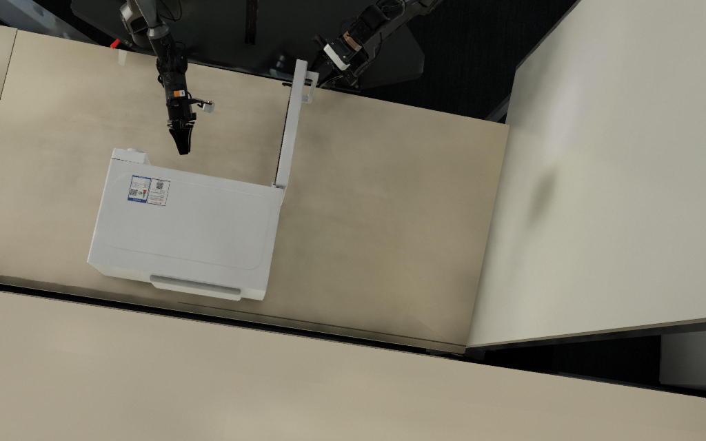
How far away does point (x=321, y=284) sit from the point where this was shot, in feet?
6.8
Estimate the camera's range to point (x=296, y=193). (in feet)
7.0
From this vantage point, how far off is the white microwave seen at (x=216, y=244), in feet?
5.9
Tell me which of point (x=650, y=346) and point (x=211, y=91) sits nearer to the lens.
point (x=211, y=91)
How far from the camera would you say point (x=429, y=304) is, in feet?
6.9
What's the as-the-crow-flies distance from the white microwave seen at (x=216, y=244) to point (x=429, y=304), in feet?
2.2
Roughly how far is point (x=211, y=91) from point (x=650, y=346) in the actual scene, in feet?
6.8
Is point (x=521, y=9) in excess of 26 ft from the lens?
no
